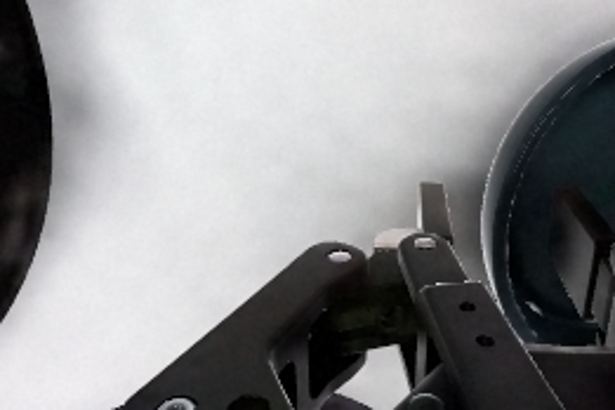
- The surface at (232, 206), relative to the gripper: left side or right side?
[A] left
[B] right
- [A] left
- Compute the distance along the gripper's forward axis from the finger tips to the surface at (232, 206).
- 0.5 cm
